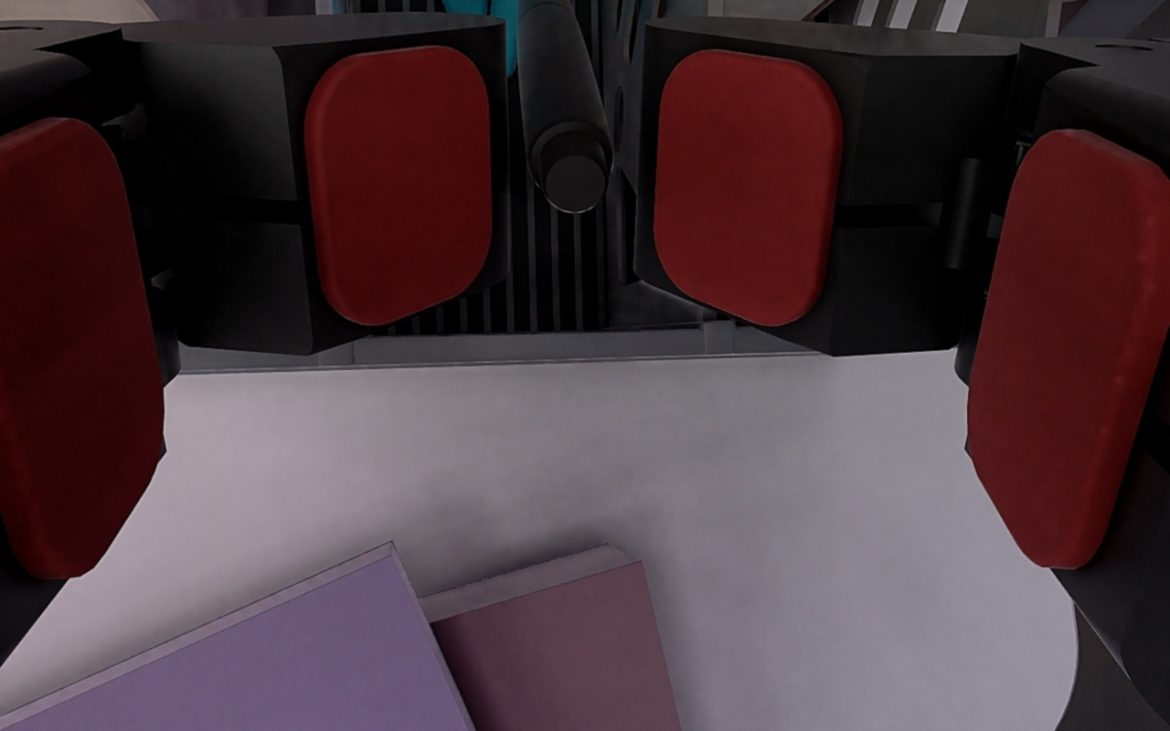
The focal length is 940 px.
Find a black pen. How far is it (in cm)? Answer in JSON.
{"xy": [567, 73], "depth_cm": 16.1}
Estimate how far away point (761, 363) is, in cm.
30.5
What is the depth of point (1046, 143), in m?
0.080
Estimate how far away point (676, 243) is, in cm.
13.6
